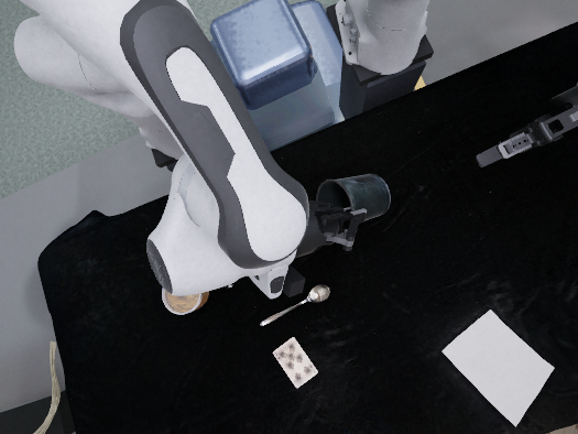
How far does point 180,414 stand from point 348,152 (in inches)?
26.35

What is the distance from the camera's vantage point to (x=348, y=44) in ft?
2.832

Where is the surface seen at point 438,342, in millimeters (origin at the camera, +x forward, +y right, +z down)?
(794, 297, 247)

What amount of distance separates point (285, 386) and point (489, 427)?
0.390m

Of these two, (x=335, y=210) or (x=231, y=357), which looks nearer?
(x=335, y=210)

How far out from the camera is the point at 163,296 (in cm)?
79.6

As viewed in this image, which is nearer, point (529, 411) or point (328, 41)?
point (529, 411)

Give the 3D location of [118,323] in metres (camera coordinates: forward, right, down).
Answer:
(0.861, -0.385, 0.239)

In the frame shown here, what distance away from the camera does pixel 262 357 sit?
32.37 inches

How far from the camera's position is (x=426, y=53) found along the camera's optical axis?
847mm

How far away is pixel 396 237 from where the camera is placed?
0.827m

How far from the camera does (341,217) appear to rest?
0.588 metres

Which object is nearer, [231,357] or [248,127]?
[248,127]

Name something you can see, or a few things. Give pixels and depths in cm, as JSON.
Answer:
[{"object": "silver spoon", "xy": [320, 289], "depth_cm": 82.1}, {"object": "white playing card", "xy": [297, 362], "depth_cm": 81.2}, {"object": "white napkin", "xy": [489, 371], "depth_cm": 76.6}]

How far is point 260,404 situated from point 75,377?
1.383 ft

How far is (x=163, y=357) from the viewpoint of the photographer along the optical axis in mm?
842

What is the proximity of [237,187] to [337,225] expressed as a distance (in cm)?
27.9

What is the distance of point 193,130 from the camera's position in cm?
28.9
